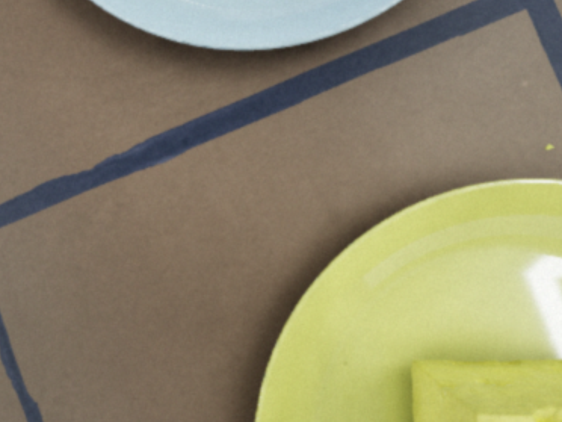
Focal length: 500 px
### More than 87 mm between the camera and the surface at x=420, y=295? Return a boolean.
True

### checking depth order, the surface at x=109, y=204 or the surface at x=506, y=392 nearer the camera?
The surface at x=506, y=392 is closest.

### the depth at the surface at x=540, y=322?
Its depth is about 187 mm.

